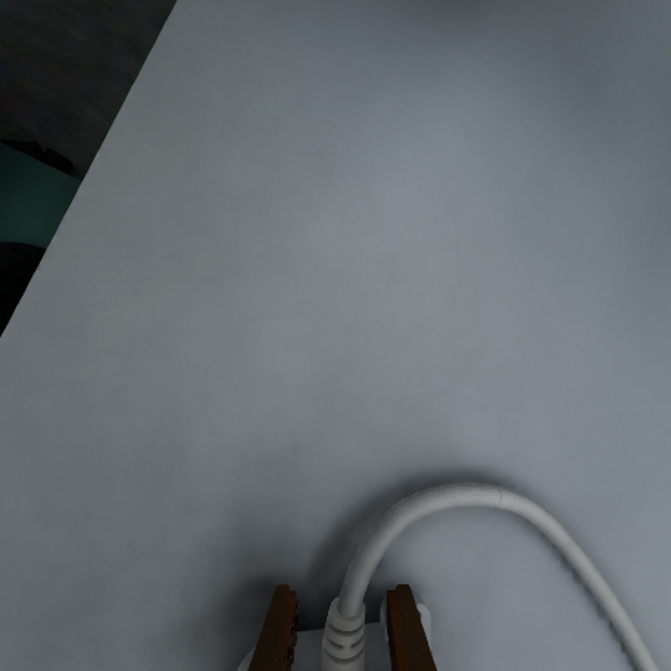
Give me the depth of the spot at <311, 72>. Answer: around 11.0 centimeters
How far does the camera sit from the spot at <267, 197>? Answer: around 10.8 centimeters
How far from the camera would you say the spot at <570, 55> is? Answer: around 12.2 centimeters
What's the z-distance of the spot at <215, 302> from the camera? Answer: around 10.5 centimeters
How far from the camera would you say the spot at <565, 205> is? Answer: around 12.0 centimeters
